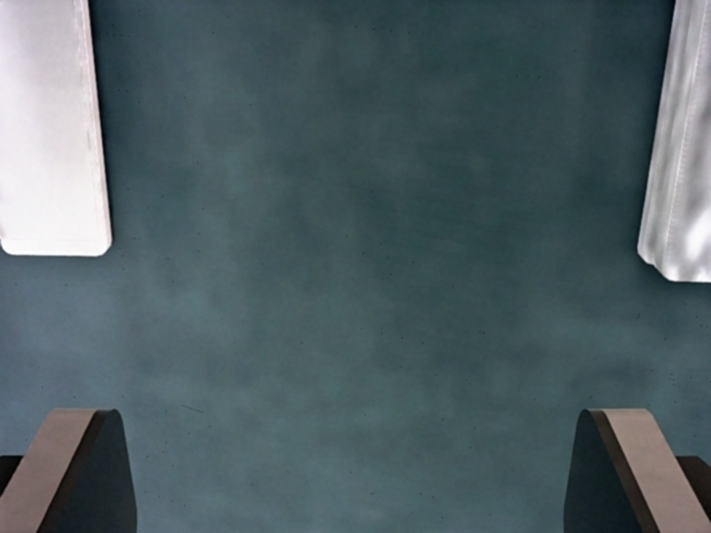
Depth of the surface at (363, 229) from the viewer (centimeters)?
It's 22.1 centimeters away.

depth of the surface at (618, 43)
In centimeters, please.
Depth: 20.2 centimeters.

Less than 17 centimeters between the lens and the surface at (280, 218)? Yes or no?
No.

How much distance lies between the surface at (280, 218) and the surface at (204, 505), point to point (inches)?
Approximately 3.9 inches.

